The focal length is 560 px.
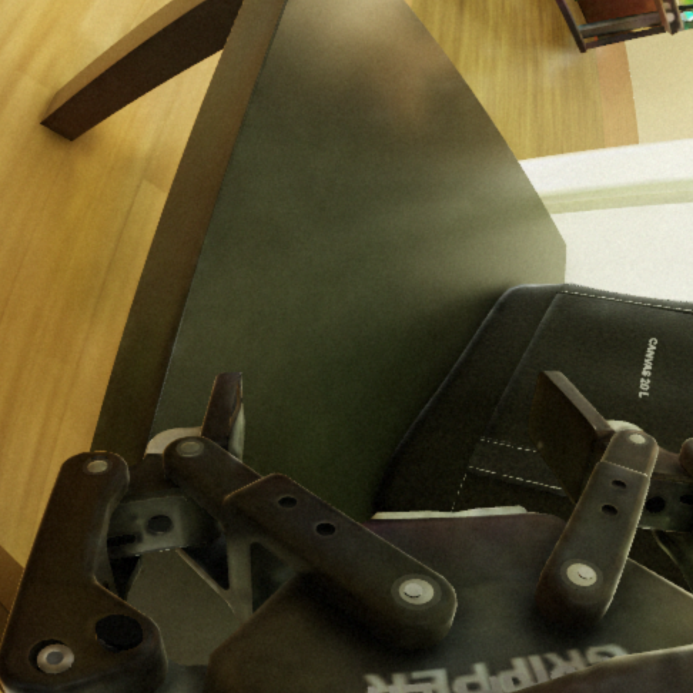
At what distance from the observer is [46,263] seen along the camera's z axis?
1.966 feet

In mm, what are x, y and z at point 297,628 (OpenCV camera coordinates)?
(-6, 39, 72)

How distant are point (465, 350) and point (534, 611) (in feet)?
1.288

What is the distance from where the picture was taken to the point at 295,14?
300 millimetres

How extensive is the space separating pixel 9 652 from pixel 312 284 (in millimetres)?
264

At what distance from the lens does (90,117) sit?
56.1 cm

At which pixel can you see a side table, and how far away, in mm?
(380, 206), 363 mm

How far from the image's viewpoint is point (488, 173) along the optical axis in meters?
0.516

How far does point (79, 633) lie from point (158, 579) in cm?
18.3

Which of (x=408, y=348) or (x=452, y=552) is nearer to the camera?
(x=452, y=552)

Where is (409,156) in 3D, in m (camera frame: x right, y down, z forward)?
(0.049, -0.139, 0.397)

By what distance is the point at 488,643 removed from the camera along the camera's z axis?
7.0cm

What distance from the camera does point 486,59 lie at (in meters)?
1.724

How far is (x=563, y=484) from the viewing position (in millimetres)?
141

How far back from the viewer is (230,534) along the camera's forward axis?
0.093 metres

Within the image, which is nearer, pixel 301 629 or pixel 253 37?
pixel 301 629

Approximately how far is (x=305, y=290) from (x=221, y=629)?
18.5 centimetres
